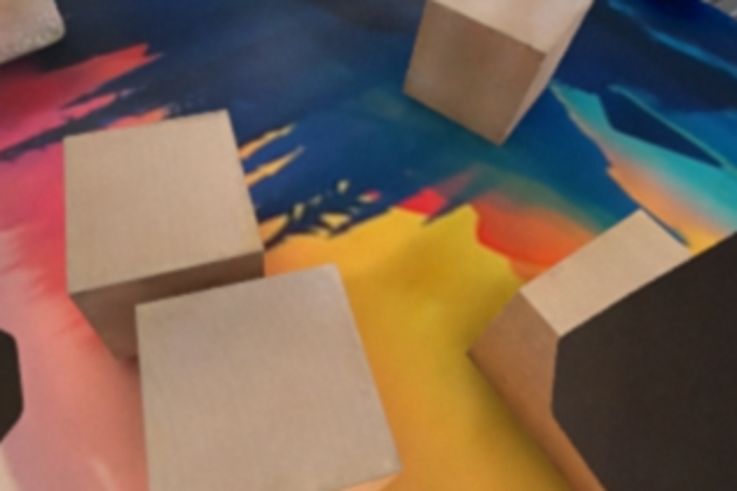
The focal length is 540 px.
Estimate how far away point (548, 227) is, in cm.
24.2
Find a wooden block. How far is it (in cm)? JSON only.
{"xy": [237, 457], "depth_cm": 12.7}
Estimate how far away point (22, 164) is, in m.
0.25
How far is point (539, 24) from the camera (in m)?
0.23
